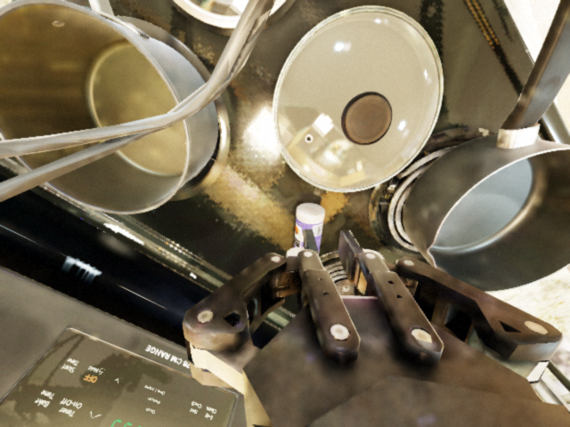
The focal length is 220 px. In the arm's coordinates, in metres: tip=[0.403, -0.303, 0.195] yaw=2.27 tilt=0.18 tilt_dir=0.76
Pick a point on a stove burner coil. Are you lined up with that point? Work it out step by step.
Stove burner coil: at (424, 159)
Where the gripper would land: (308, 175)
Error right in the image ≈ 0.169 m
Error up in the image ≈ 0.021 m
Image right, in the arm's axes = (cos(yaw), sin(yaw)) = (cos(2.27), sin(2.27)) = (-0.644, 0.765)
Image up, in the arm's axes = (-sin(yaw), cos(yaw)) = (-0.765, -0.644)
Move = error right × image right + error up × image up = 0.169 × (-0.644, 0.765) + 0.021 × (-0.765, -0.644) = (-0.125, 0.116) m
Goal = tip + move = (0.403, -0.303) + (-0.125, 0.116) = (0.278, -0.187) m
Length of the move = √((-0.125)² + 0.116²) = 0.171 m
Lined up (within 0.02 m)? 0.171 ≥ 0.02, so no
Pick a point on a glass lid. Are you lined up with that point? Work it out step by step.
Glass lid: at (334, 107)
Where the gripper would land: (308, 175)
Error right in the image ≈ 0.022 m
Error up in the image ≈ 0.088 m
Image right, in the arm's axes = (cos(yaw), sin(yaw)) = (cos(2.27), sin(2.27)) = (-0.644, 0.765)
Image up, in the arm's axes = (-sin(yaw), cos(yaw)) = (-0.765, -0.644)
Move = error right × image right + error up × image up = 0.022 × (-0.644, 0.765) + 0.088 × (-0.765, -0.644) = (-0.081, -0.040) m
Goal = tip + move = (0.403, -0.303) + (-0.081, -0.040) = (0.322, -0.343) m
Length of the move = √((-0.081)² + (-0.040)²) = 0.090 m
Lined up (within 0.02 m)? 0.090 ≥ 0.02, so no
